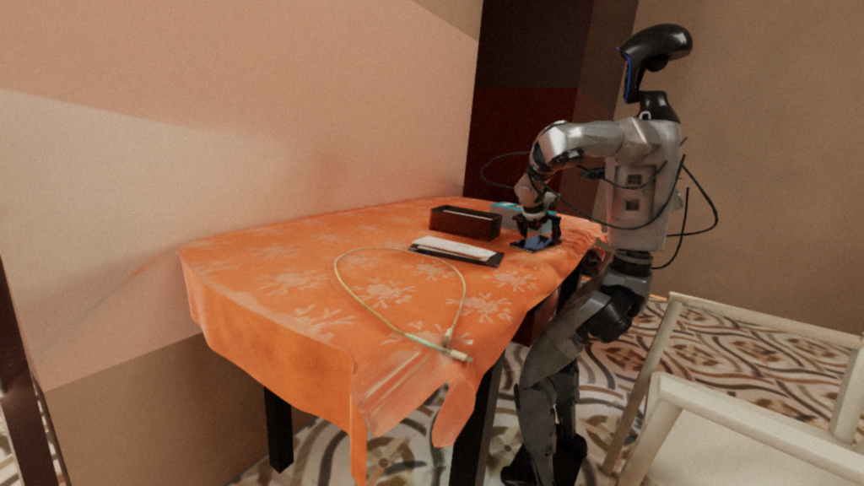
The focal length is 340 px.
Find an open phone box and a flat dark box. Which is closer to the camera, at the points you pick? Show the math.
Open phone box: at (483, 229), depth ≈ 90.0 cm
Flat dark box: at (498, 259), depth ≈ 75.0 cm
Comparison: 75.0 < 90.0
Closer: flat dark box
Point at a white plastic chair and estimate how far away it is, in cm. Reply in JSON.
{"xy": [667, 442], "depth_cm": 72.0}
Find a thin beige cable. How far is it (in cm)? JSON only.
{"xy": [464, 356], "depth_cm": 40.8}
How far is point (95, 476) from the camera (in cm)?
72.6
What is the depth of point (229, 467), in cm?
99.7
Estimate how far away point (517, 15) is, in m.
1.503
